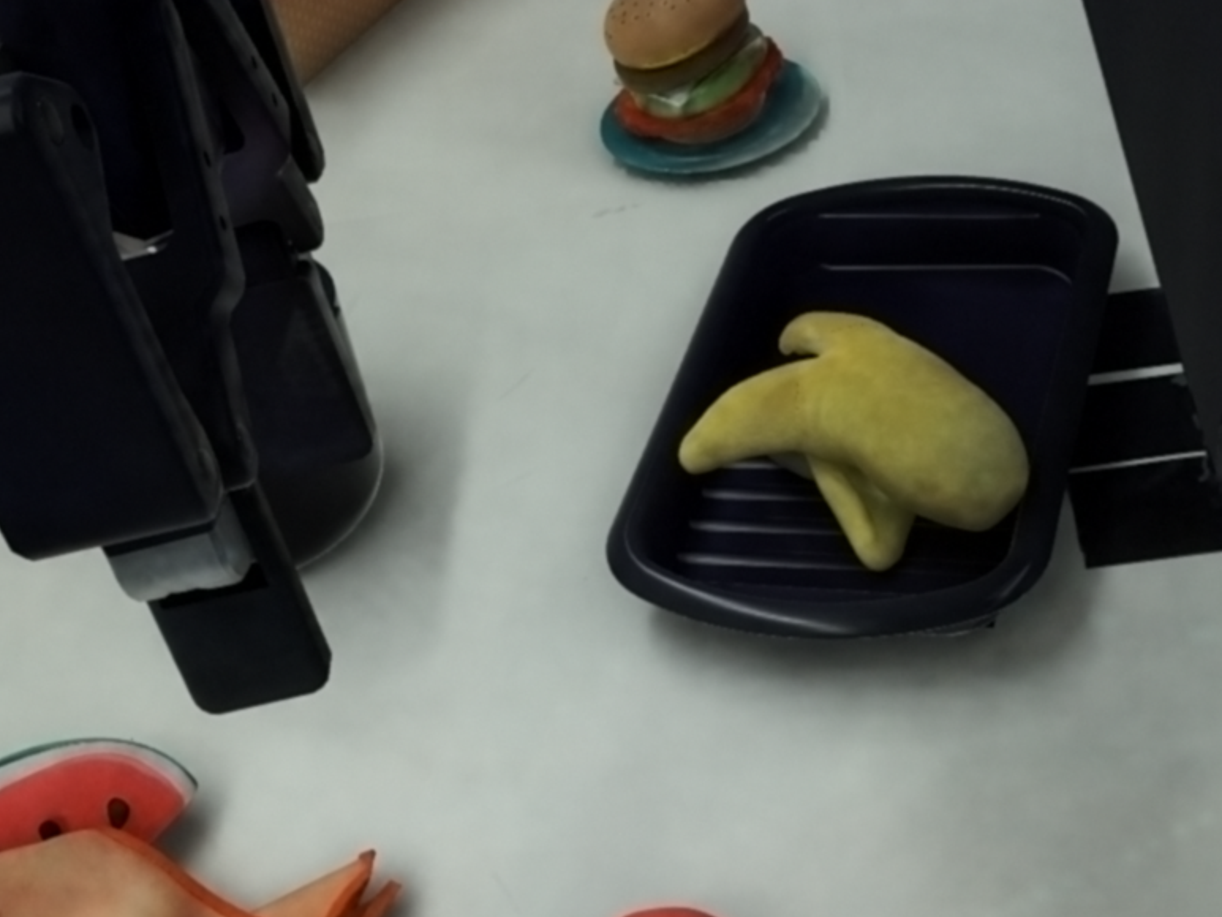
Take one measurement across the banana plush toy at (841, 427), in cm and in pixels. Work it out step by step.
Real size: about 10.3 cm
Edges: (749, 378), (1005, 515)
Apparent size = sqrt((1005 - 749)^2 + (515 - 378)^2) = 290 px
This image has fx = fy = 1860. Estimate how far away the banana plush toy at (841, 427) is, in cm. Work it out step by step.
Distance = focal length * real size / apparent size = 1860 * 10.3 / 290 = 66.1 cm
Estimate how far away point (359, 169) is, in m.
0.92
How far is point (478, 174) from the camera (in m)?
0.89
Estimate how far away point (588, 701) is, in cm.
64.2
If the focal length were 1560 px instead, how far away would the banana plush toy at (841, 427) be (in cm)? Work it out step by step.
Distance = focal length * real size / apparent size = 1560 * 10.3 / 290 = 55.4 cm
